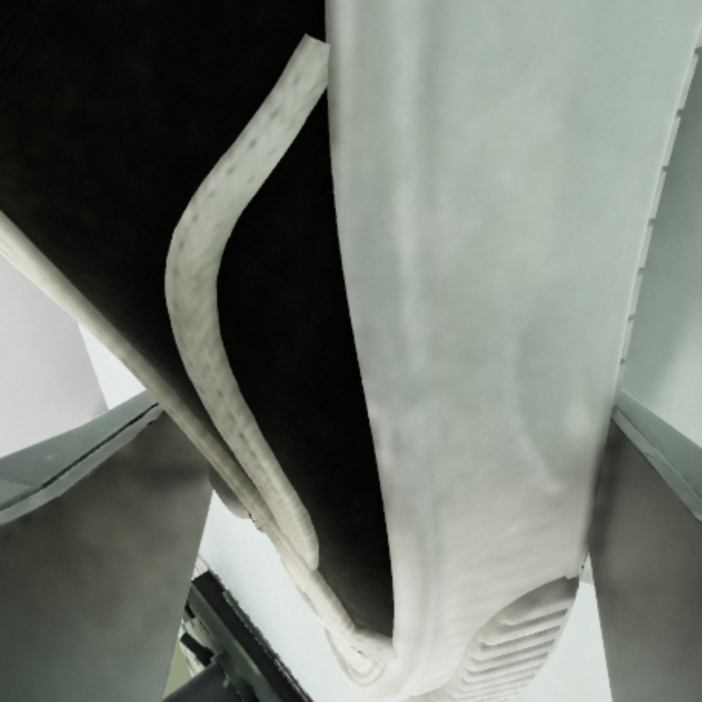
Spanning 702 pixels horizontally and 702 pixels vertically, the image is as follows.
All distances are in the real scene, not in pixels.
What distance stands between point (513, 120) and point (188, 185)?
0.032 metres

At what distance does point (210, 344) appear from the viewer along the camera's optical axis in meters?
0.092

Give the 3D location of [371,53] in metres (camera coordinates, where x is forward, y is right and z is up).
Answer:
(0.074, 0.002, 0.027)

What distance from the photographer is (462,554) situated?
122mm

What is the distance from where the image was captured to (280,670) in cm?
61.0

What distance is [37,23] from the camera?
0.241ft

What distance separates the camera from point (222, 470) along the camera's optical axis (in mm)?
115

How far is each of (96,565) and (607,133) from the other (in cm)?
7.4

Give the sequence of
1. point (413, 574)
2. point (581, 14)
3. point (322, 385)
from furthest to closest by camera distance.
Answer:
point (413, 574) → point (322, 385) → point (581, 14)

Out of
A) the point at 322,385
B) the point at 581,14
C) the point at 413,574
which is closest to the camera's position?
the point at 581,14

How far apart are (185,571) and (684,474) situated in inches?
3.05

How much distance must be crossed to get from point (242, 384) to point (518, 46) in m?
0.048

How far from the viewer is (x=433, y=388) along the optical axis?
0.102 metres

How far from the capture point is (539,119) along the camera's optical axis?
0.270ft

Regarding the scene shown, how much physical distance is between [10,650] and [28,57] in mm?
54

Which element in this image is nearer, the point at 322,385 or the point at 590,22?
the point at 590,22

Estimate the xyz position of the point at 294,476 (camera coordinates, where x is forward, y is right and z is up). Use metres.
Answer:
(0.109, -0.007, -0.016)

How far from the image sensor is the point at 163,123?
76mm

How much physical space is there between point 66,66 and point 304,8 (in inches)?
0.88

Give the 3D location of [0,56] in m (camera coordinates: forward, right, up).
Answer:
(0.075, -0.031, 0.026)

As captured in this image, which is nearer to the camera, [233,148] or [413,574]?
[233,148]

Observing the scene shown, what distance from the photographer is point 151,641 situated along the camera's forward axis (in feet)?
0.398

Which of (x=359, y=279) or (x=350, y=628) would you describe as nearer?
(x=359, y=279)
